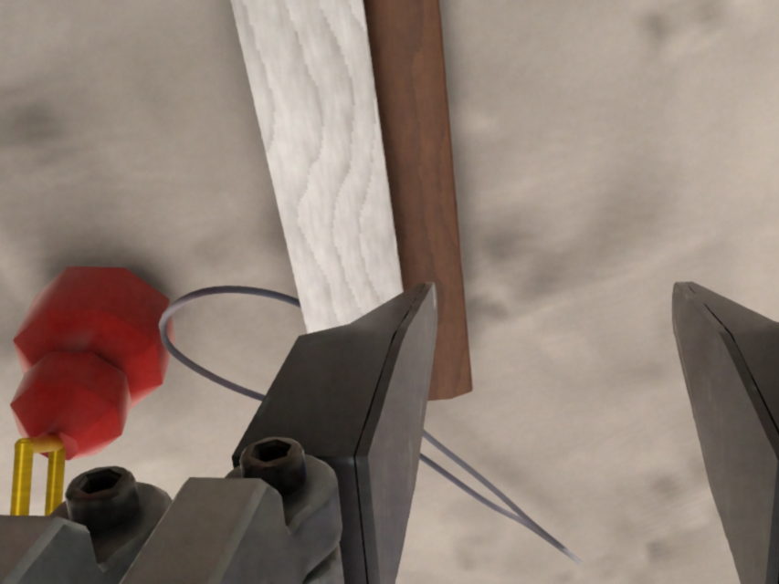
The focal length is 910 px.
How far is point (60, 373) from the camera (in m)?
0.178
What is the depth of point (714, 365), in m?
0.106
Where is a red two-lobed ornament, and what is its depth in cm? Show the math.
Position in the image: (114, 361)
Edges: (16, 391), (153, 391)
Size in the image = 153 − 16 = 137 px
Physical size ≈ 2.9 cm
Distance = focal length × physical size / size in the image = 910 × 2.9 / 137 = 19.3 cm
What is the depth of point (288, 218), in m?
0.171
